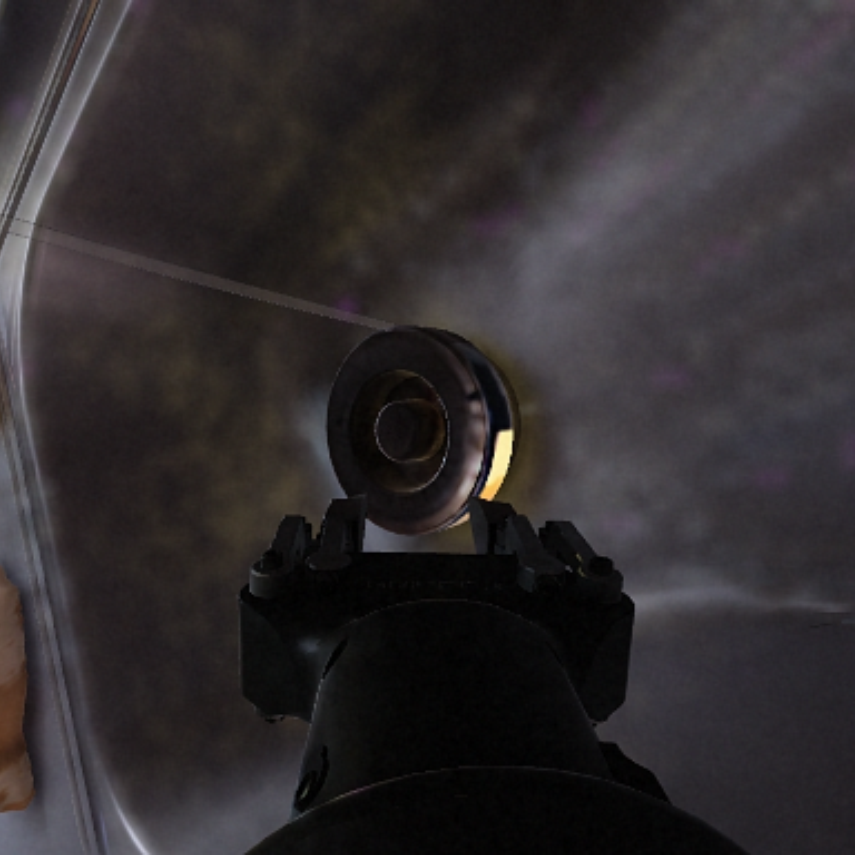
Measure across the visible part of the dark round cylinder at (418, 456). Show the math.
True size ≈ 13.5 cm
Opposite edges: (418, 327), (418, 533)
Size in pixels = 533 - 327 = 206 px
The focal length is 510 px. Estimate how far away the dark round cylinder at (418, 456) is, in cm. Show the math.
Depth = focal length × true size / size in pixels = 510 × 13.5 / 206 = 33.4 cm
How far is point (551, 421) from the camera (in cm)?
31.6
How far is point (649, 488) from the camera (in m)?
0.278
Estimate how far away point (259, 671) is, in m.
0.113
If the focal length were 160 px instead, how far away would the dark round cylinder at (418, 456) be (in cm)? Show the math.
Depth = focal length × true size / size in pixels = 160 × 13.5 / 206 = 10.5 cm
